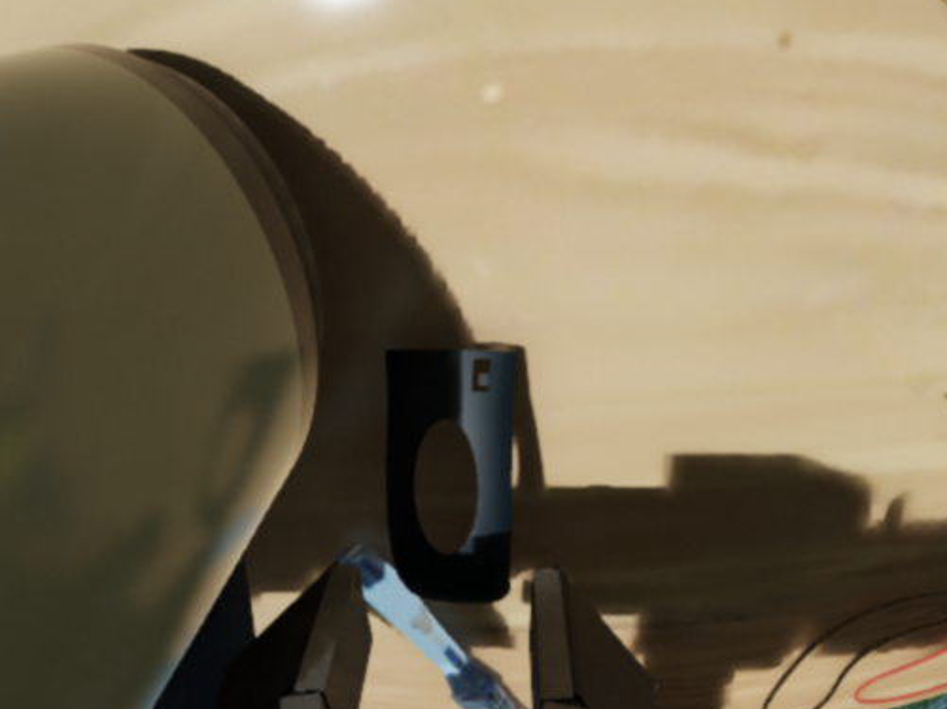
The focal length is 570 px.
What planar move lines the claw up with the paint brush seen at (405, 615), no forward motion (cm)? Use a full sentence. Answer: Pointing the fingers straight at the paint brush seen at (405, 615) calls for a shift of 2.2 centimeters to the left and 5.5 centimeters down.
What's the z-distance of the paint brush seen at (405, 615) from the camera (cm)? Use a full sentence. Answer: The distance from the camera to the paint brush seen at (405, 615) is 20.3 centimeters.
Measured only along the gripper's pointing direction, how far away from the fingertips is the spot at (464, 683) (cm)? Use a full sentence. Answer: Only counting the approach direction, the spot at (464, 683) is forward of the fingertip plane by 4.9 centimeters.
Q: in the end effector's frame, how should the end effector translate to align with the spot at (942, 687) (cm)? Use a full sentence. Answer: The gripper is lined up with the spot at (942, 687) once it moves 27.9 centimeters to the right and 15.4 centimeters down.
Follow the gripper's pointing line: does it get within 4 centimeters of the spot at (464, 683)? Write 1 for yes and 0 for no. Answer: 0
